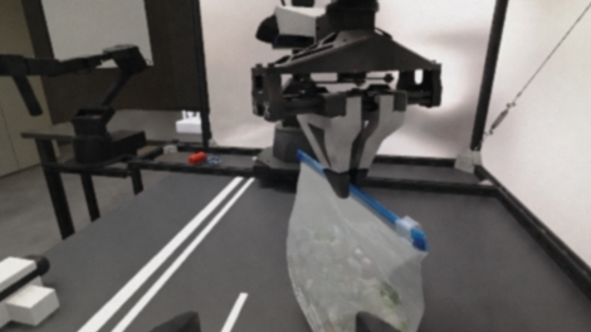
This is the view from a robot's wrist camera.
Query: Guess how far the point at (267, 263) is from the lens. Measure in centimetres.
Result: 43.8cm.
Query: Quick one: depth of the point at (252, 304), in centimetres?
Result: 36.9cm.
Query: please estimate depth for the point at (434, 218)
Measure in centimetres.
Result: 54.9cm.
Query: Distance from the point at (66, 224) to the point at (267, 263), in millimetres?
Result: 778mm.
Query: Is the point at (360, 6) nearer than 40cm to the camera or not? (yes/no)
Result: Yes.
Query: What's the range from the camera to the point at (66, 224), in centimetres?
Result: 89.3cm.
